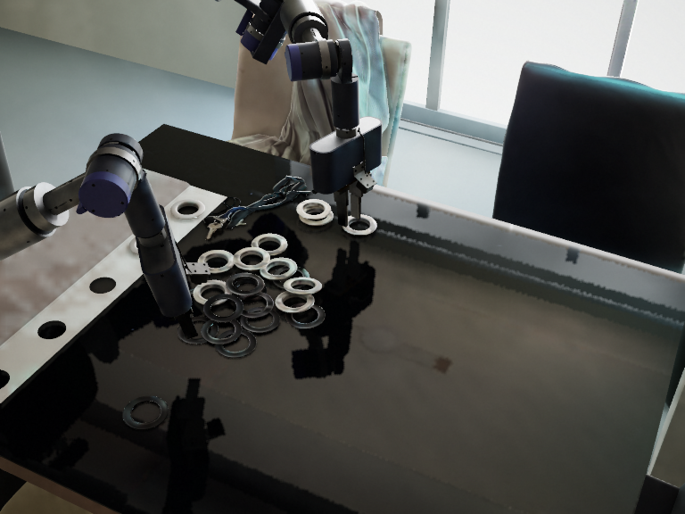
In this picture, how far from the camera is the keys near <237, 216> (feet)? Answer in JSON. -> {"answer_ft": 5.5}
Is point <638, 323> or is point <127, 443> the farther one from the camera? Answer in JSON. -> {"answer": "point <638, 323>"}
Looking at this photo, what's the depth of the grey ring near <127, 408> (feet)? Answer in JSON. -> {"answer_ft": 4.3}
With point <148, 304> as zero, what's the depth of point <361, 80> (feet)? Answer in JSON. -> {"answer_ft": 1.9}
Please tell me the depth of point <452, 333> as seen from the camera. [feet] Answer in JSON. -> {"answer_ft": 4.7}
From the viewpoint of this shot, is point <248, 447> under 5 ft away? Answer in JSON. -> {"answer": true}
